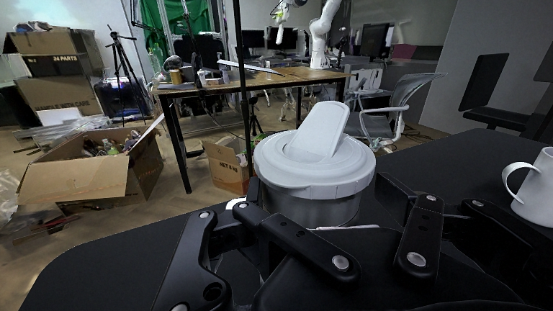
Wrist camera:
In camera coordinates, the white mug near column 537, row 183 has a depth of 0.367 m.
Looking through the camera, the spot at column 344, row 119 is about 0.152 m away.
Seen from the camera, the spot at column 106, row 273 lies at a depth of 0.317 m.
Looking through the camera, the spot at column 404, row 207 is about 0.123 m away.
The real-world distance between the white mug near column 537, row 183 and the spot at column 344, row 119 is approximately 0.470 m.
